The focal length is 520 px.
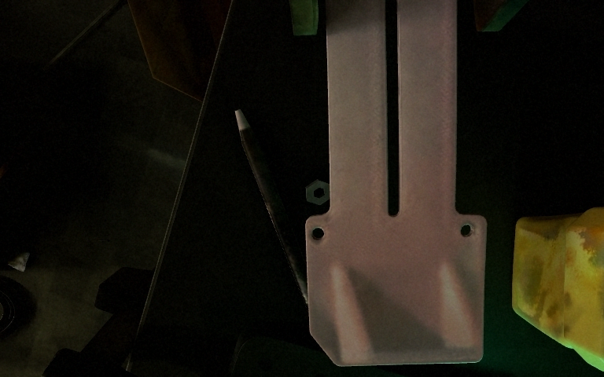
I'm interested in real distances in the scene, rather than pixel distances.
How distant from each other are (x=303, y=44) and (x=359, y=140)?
0.243 ft

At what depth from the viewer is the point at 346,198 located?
0.545ft

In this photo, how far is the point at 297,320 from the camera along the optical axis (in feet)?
0.78

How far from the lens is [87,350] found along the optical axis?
230 millimetres

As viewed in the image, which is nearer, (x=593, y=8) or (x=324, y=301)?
(x=324, y=301)

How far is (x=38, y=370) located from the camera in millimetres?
1045

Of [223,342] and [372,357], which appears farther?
[223,342]

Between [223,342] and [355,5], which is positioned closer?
[355,5]

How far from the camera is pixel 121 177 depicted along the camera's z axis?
0.99m

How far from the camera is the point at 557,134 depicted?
228 millimetres

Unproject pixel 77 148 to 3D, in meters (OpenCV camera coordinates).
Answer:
(-0.421, -0.076, 0.982)

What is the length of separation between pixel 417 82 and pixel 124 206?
0.92 meters

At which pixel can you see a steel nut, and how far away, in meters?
(316,199), 0.224 meters

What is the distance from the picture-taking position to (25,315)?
3.372ft

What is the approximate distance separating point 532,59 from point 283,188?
0.394 feet

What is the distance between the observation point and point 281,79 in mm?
222

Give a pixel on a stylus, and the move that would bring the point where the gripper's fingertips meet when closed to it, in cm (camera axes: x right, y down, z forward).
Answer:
(295, 261), offset (-3.1, 8.8, 6.4)

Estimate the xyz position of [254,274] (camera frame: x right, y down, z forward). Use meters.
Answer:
(-0.021, 0.038, 0.234)

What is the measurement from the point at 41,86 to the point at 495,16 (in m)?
0.99

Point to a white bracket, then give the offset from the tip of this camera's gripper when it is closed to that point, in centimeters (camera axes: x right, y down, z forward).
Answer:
[402,272], offset (0.4, 8.4, 0.8)
